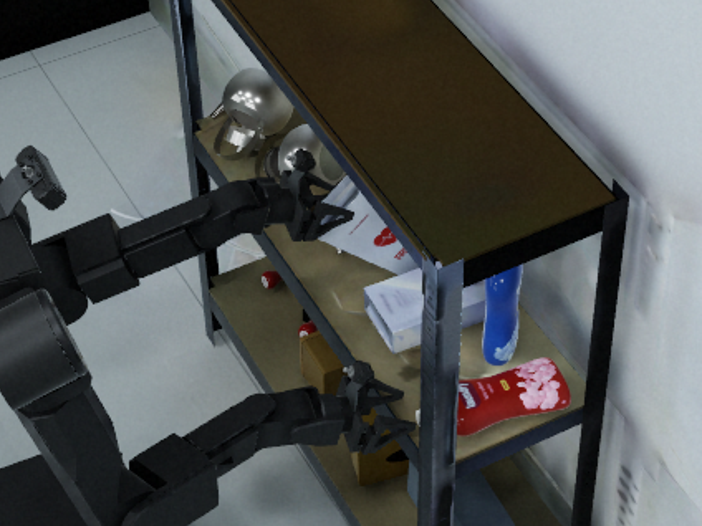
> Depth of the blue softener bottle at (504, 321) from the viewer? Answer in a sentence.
The blue softener bottle at (504, 321) sits 2.88 m from the camera.
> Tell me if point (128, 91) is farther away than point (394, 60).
yes
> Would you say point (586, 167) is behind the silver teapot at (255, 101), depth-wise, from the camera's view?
no
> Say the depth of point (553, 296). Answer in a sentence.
The distance from the camera to point (553, 296) is 3.04 m.
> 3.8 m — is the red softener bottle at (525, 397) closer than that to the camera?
yes
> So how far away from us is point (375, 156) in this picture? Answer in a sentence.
Point (375, 156) has a depth from the camera of 2.65 m.
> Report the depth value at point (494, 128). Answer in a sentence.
In this image, the depth of point (494, 128) is roughly 2.69 m.
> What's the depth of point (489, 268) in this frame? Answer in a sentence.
The camera depth at point (489, 268) is 2.55 m.
